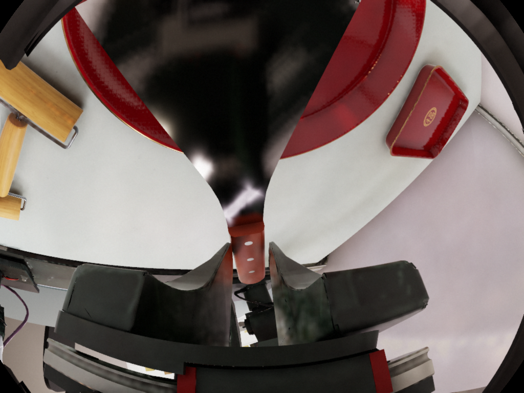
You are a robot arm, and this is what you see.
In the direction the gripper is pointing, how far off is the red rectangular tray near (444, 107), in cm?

About 22.3 cm

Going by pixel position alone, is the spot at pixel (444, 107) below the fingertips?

No

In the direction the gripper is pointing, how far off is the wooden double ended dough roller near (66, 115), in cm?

About 3.5 cm

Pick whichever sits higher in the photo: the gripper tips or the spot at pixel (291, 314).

The gripper tips

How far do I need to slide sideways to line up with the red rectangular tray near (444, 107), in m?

0.377 m right

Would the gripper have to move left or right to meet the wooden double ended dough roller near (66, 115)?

Left

